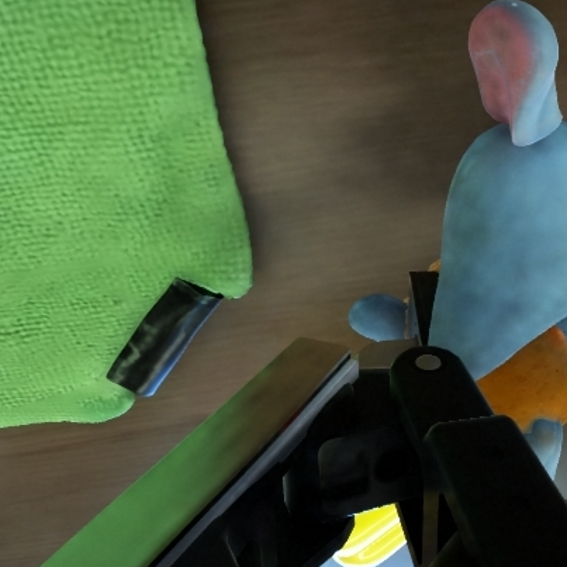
distance from point (x=127, y=286) to the plush toy at pixel (x=560, y=207): 11.8 cm
point (x=210, y=549) depth from viewpoint: 9.1 cm
point (x=127, y=286) camera range: 20.4 cm
lens-to-plush toy at pixel (x=560, y=207) distance: 12.6 cm
point (x=204, y=484) vs point (x=231, y=193) farther: point (x=231, y=193)
